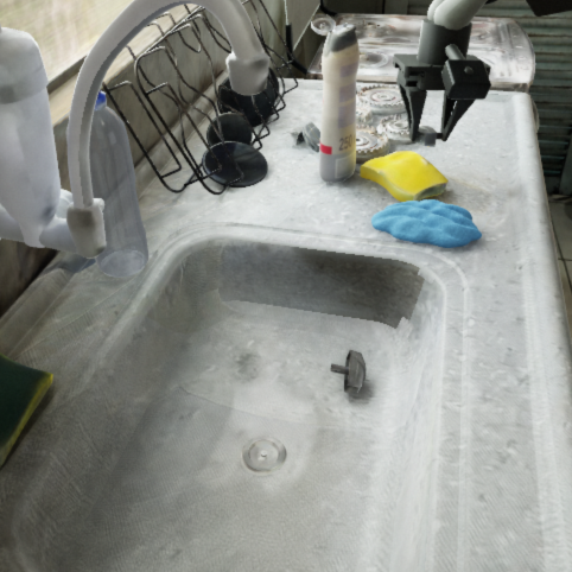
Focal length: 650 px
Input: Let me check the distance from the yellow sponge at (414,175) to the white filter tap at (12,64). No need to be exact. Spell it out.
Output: fifty-six centimetres
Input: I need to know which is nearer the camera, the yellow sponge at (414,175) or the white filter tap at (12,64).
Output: the white filter tap
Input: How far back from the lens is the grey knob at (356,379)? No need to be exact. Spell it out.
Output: seventy-three centimetres
